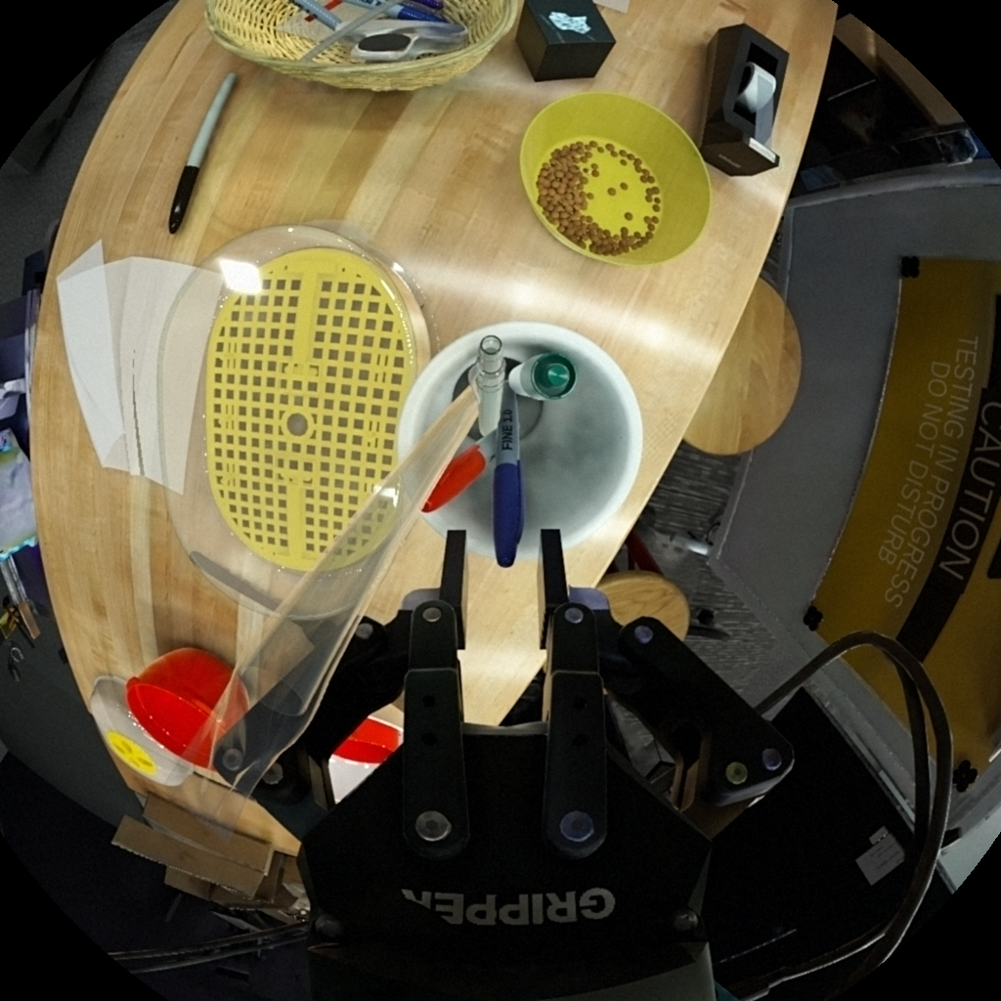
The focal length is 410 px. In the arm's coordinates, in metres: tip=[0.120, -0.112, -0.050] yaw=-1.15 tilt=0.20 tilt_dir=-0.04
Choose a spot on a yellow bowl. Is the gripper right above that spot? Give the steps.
Yellow bowl: pixel (611, 117)
Going straight down, the gripper lands at: (500, 532)
Offset right in the image ≈ 0.081 m
Offset up in the image ≈ 0.232 m
Image right, in the arm's axes = (cos(yaw), sin(yaw)) = (cos(-1.15), sin(-1.15)) = (0.408, -0.913)
Image up, in the arm's axes = (-sin(yaw), cos(yaw)) = (0.913, 0.408)
Move = offset right × image right + offset up × image up = 0.081 × (0.408, -0.913) + 0.232 × (0.913, 0.408) = (0.245, 0.021) m
Target = tip + move = (0.120, -0.112) + (0.245, 0.021) = (0.365, -0.091) m
Length of the move = √(0.245² + 0.021²) = 0.246 m
Lined up (within 0.02 m)? 0.246 ≥ 0.02, so no
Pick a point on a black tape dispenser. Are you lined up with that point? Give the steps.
Black tape dispenser: pixel (747, 143)
Going straight down, the gripper lands at: (500, 532)
Offset right in the image ≈ 0.157 m
Offset up in the image ≈ 0.217 m
Image right, in the arm's axes = (cos(yaw), sin(yaw)) = (cos(-1.15), sin(-1.15)) = (0.408, -0.913)
Image up, in the arm's axes = (-sin(yaw), cos(yaw)) = (0.913, 0.408)
Move = offset right × image right + offset up × image up = 0.157 × (0.408, -0.913) + 0.217 × (0.913, 0.408) = (0.262, -0.055) m
Target = tip + move = (0.120, -0.112) + (0.262, -0.055) = (0.382, -0.167) m
Length of the move = √(0.262² + (-0.055)²) = 0.268 m
Lined up (within 0.02 m)? 0.268 ≥ 0.02, so no
